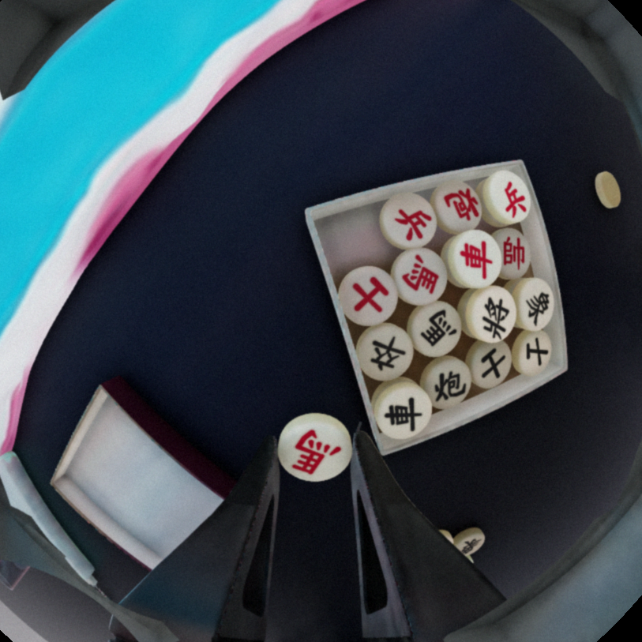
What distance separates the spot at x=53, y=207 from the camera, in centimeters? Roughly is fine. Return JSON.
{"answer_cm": 8}

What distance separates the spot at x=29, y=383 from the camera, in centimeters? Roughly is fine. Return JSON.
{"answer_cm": 15}

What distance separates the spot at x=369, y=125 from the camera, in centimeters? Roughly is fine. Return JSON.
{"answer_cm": 13}

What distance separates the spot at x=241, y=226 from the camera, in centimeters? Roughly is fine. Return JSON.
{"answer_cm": 14}

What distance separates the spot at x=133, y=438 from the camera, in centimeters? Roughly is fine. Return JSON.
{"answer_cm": 15}

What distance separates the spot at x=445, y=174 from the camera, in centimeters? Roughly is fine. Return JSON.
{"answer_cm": 12}

